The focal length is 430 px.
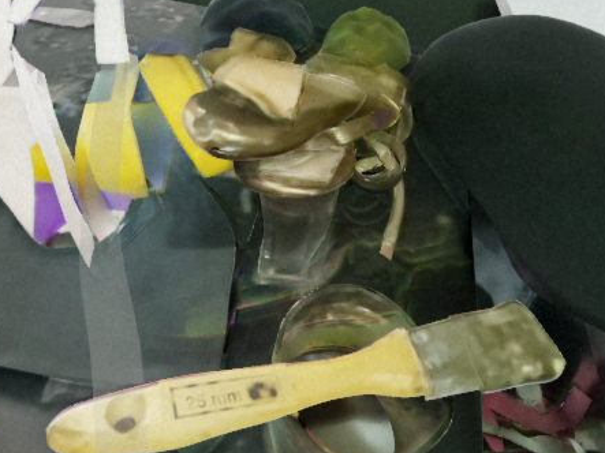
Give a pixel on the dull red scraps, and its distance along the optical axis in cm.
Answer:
(571, 412), 50.6 cm

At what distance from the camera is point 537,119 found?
0.284 metres

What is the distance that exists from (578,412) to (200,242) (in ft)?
1.663

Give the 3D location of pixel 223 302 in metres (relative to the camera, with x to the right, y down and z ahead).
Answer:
(-0.040, 0.038, 0.214)

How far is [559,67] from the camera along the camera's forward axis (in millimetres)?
316

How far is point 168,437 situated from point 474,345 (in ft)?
0.323

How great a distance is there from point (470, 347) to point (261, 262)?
0.135 m

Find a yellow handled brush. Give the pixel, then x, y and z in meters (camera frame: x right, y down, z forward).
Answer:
(510, 352), at (0.067, 0.041, 0.141)

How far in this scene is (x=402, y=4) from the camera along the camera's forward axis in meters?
0.679

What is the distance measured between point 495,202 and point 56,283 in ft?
0.862

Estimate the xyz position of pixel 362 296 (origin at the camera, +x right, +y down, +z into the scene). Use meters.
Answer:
(0.022, 0.026, 0.158)

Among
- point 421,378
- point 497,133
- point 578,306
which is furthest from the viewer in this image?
point 497,133

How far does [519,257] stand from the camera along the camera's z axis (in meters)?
0.256

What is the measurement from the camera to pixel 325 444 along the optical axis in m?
0.160

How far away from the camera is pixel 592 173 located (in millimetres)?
251

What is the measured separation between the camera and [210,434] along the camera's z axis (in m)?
0.122

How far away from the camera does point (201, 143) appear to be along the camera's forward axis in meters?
0.198

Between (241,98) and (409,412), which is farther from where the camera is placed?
(241,98)

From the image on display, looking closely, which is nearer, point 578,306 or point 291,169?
point 291,169
